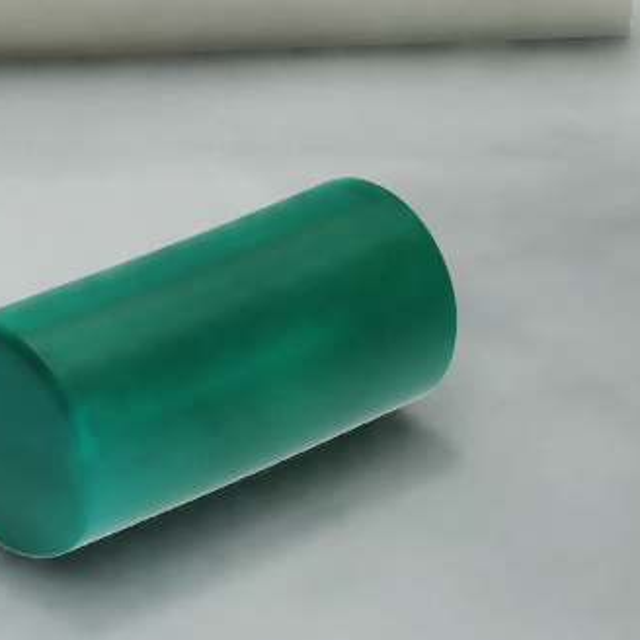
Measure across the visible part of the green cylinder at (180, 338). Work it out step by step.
True size ≈ 2.9 cm
Edges: (146, 254), (237, 479)
Size in the image = √((237 - 146)² + (479 - 254)²) = 243 px
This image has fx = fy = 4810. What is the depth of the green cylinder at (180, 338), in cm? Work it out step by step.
Distance from the camera = focal length × true size / size in the image = 4810 × 2.9 / 243 = 57.4 cm
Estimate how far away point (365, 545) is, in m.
0.574
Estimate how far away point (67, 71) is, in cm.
69.3
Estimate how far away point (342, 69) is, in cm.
69.5
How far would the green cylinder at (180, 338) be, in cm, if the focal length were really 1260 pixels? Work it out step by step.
Distance from the camera = focal length × true size / size in the image = 1260 × 2.9 / 243 = 15.0 cm
